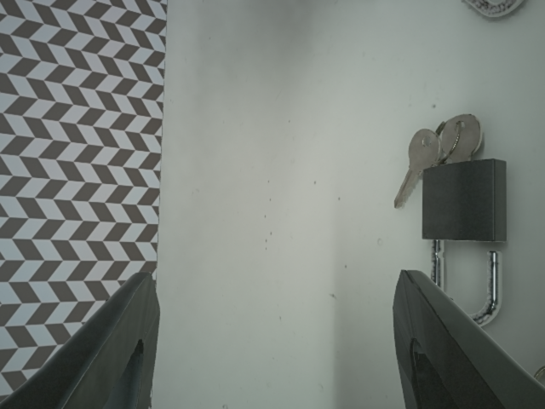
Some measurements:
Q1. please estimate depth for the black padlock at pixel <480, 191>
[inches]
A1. Roughly 5.9 in from the viewpoint.

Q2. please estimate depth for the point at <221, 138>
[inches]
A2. Roughly 15.3 in from the viewpoint.

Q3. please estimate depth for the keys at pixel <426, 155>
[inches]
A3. Roughly 7.0 in from the viewpoint.

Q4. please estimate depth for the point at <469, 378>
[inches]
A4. Roughly 2.5 in from the viewpoint.

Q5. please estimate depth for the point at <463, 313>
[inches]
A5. Roughly 3.1 in from the viewpoint.

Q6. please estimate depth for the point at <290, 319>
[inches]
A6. Roughly 10.6 in from the viewpoint.

